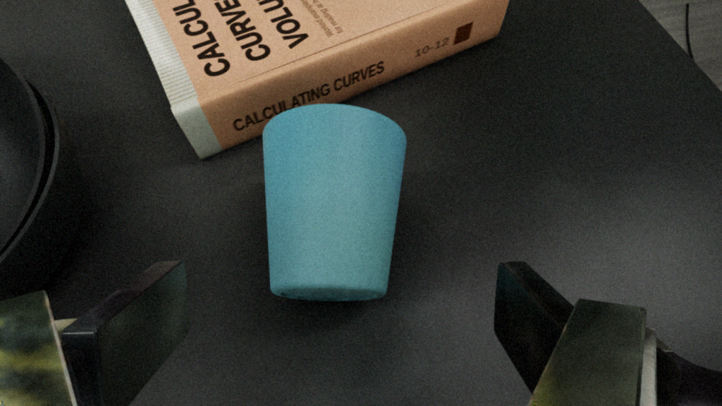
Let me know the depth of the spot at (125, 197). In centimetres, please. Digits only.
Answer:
24.7
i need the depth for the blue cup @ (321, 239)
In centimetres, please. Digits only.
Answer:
17.0
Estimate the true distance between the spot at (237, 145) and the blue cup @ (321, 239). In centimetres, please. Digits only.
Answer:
12.8
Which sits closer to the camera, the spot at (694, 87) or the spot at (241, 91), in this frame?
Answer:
spot at (241, 91)
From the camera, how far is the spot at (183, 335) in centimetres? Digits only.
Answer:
10.7
